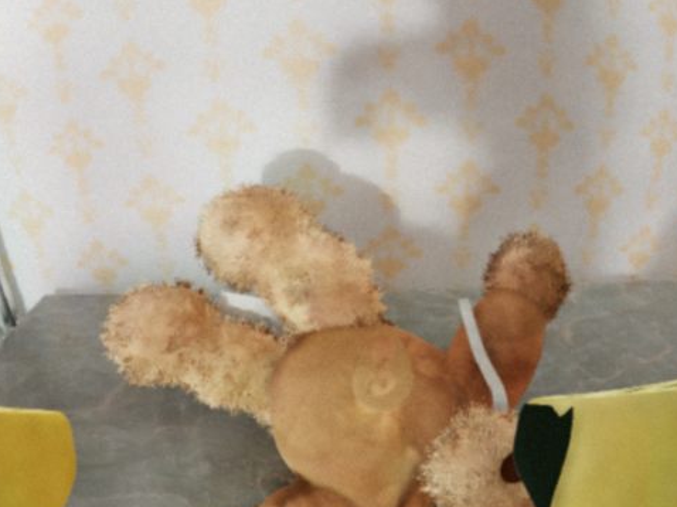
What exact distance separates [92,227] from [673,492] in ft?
1.561

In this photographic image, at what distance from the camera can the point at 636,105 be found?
38.4 cm

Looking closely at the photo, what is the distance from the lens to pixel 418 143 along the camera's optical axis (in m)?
0.399

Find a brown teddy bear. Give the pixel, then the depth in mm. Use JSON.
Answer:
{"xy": [350, 446], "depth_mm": 193}

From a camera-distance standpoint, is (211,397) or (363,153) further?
(363,153)

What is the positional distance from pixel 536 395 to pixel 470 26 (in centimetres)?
29.2

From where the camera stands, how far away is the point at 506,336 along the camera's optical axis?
8.16 inches

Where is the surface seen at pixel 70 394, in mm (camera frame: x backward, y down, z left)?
(-296, 105, 196)

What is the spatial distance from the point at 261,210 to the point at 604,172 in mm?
347

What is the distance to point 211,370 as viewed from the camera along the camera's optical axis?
0.236m

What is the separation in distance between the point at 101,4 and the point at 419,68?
0.916 feet

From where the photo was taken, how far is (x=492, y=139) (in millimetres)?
398

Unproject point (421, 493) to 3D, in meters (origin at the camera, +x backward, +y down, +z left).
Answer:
(-0.170, 0.095, -0.036)

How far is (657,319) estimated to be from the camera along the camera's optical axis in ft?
1.234

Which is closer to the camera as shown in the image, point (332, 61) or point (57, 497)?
point (57, 497)

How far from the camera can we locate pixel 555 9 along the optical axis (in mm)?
347

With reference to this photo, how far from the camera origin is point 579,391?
301mm
